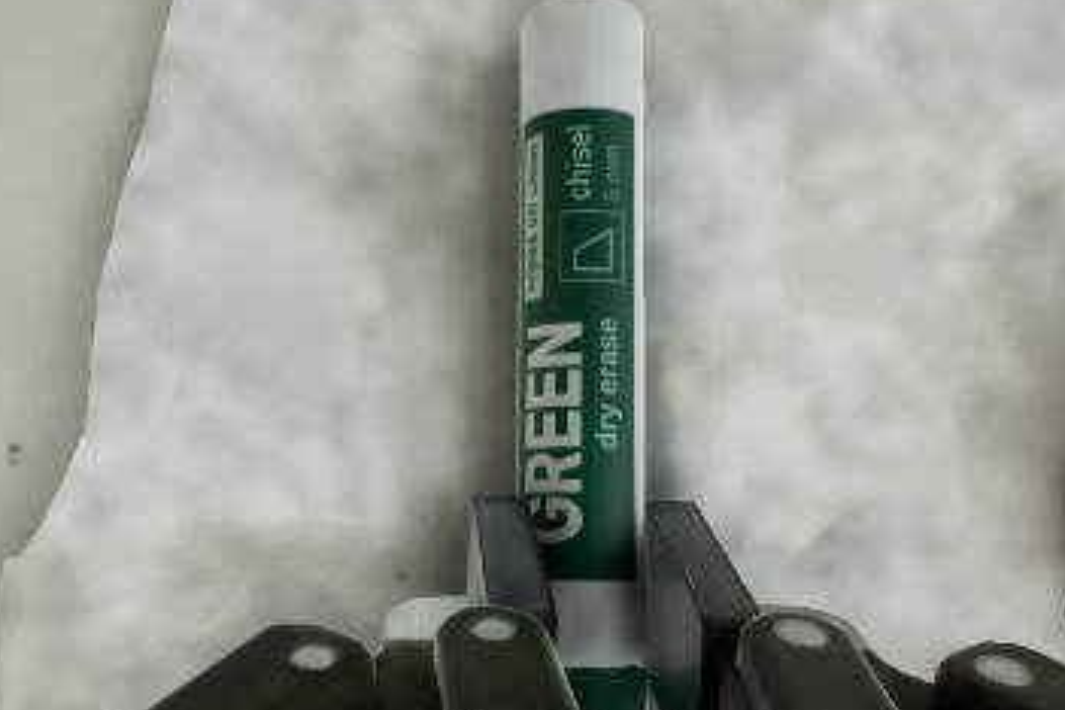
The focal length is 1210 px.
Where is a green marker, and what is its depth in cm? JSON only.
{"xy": [596, 268], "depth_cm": 16.2}
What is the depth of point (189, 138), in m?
0.178
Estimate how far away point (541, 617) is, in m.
0.132
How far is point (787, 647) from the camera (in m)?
0.121
